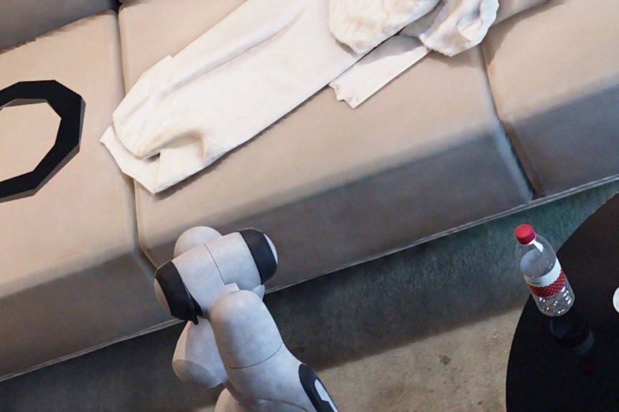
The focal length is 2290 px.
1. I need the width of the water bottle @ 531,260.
My estimate is 0.06 m.
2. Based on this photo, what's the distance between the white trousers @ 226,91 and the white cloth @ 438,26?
Somewhere around 0.45 m.
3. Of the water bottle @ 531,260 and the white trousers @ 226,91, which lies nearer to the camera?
The water bottle is in front.
